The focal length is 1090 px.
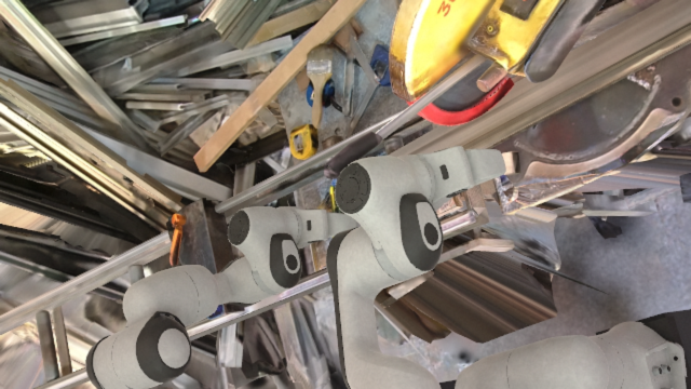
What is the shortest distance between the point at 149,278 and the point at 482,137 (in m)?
0.656

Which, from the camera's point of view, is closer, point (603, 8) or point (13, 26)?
point (603, 8)

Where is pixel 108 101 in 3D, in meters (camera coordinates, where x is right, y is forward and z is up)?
(-0.605, 2.783, 0.238)

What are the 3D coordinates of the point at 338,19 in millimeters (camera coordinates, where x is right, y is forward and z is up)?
(-15, 2377, 380)

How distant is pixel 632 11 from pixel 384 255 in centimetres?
64.3

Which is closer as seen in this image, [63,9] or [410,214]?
[410,214]

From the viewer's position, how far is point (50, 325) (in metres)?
3.054

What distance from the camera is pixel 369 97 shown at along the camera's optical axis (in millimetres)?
2307

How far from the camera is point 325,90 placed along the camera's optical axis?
2403mm

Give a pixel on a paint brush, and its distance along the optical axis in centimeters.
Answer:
(320,64), 239.7 centimeters

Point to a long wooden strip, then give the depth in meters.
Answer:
[338, 18], 2.377 meters

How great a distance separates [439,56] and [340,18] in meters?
0.754

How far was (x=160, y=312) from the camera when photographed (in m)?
1.870

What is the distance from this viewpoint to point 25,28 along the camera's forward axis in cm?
251.0

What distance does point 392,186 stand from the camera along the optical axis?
1.506 m

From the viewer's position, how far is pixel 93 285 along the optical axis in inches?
114.51

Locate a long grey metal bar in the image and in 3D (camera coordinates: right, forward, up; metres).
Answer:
[53, 302], at (-0.806, 3.010, -0.296)

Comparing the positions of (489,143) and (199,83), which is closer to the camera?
(489,143)

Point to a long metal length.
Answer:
(235, 353)

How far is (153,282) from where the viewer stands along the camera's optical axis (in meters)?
1.926

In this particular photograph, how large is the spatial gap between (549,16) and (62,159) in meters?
1.370
